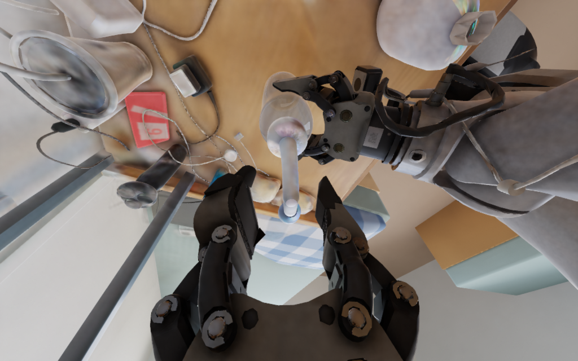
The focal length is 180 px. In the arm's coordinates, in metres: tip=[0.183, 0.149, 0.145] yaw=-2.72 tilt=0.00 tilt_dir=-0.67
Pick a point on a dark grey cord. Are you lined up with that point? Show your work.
Dark grey cord: at (42, 107)
Where the gripper would land: (285, 143)
Error right in the picture: about -0.295 m
Error up in the picture: about 0.025 m
Picture right, in the arm's axes = (cos(yaw), sin(yaw)) = (cos(-2.72), sin(-2.72)) = (-0.912, -0.409)
Picture up, in the arm's axes = (-sin(yaw), cos(yaw)) = (0.409, -0.912)
Move = error right * picture right + error up * picture up = -0.295 * (-0.912, -0.409) + 0.025 * (0.409, -0.912) = (0.279, 0.098) m
Target = tip + move = (0.183, 0.149) + (0.279, 0.098) = (0.462, 0.247) m
Length of the move = sqrt(0.279^2 + 0.098^2) = 0.296 m
Lined up (within 0.02 m)? 0.296 >= 0.02, so no
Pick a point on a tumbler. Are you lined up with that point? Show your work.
Tumbler: at (130, 75)
Where the gripper would land: (285, 143)
Error right in the picture: about -0.199 m
Error up in the picture: about 0.048 m
Picture right, in the arm's axes = (cos(yaw), sin(yaw)) = (cos(-2.72), sin(-2.72)) = (-0.912, -0.409)
Picture up, in the arm's axes = (-sin(yaw), cos(yaw)) = (0.409, -0.912)
Move = error right * picture right + error up * picture up = -0.199 * (-0.912, -0.409) + 0.048 * (0.409, -0.912) = (0.201, 0.038) m
Target = tip + move = (0.183, 0.149) + (0.201, 0.038) = (0.384, 0.187) m
Length of the move = sqrt(0.201^2 + 0.038^2) = 0.205 m
Lined up (within 0.02 m)? 0.205 >= 0.02, so no
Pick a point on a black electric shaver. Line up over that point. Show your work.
Black electric shaver: at (152, 180)
Where the gripper would land: (285, 143)
Error right in the picture: about -0.220 m
Error up in the picture: about -0.093 m
Picture right, in the arm's axes = (cos(yaw), sin(yaw)) = (cos(-2.72), sin(-2.72)) = (-0.912, -0.409)
Picture up, in the arm's axes = (-sin(yaw), cos(yaw)) = (0.409, -0.912)
Move = error right * picture right + error up * picture up = -0.220 * (-0.912, -0.409) + (-0.093) * (0.409, -0.912) = (0.163, 0.175) m
Target = tip + move = (0.183, 0.149) + (0.163, 0.175) = (0.346, 0.324) m
Length of the move = sqrt(0.163^2 + 0.175^2) = 0.239 m
Lined up already (within 0.02 m)? 0.239 >= 0.02, so no
